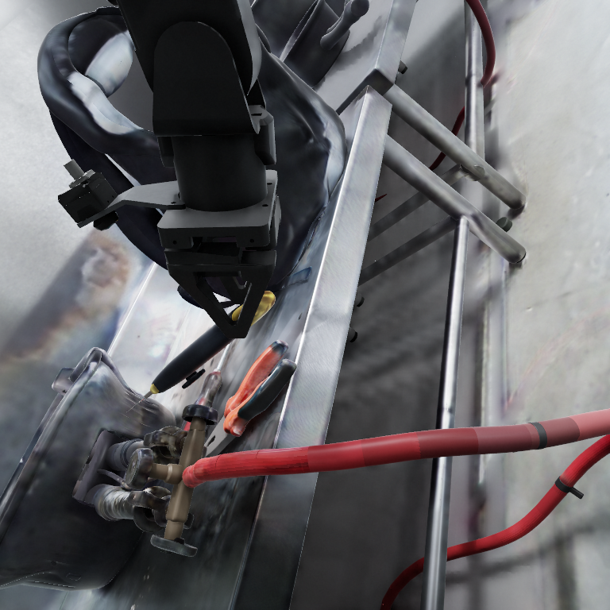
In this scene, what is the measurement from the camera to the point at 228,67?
0.762 ft

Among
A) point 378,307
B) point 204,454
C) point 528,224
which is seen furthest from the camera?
point 378,307

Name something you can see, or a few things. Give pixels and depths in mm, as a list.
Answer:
- black gas burner (91, 513): 568 mm
- screwdriver (210, 384): 612 mm
- orange handled pliers (253, 394): 461 mm
- red hose (447, 443): 309 mm

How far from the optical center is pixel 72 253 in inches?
39.55

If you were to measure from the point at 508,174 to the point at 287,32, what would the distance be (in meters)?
0.668

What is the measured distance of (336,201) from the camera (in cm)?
60.0

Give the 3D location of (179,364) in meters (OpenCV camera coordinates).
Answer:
(-0.101, 0.049, 0.377)

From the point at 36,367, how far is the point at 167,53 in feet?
2.731

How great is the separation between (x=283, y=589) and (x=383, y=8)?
0.997 meters

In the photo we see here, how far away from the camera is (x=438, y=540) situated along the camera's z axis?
538 mm

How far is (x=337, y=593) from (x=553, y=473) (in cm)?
48.6

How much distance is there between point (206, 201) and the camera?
0.281 meters

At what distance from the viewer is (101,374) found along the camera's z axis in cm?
63.4

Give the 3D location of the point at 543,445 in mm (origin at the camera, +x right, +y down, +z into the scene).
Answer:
(163, 96, 318)

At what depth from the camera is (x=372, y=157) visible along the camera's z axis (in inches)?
26.56

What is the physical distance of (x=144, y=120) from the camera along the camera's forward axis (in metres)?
1.238

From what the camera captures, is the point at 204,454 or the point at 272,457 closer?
the point at 272,457

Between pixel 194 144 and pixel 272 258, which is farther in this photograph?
pixel 272 258
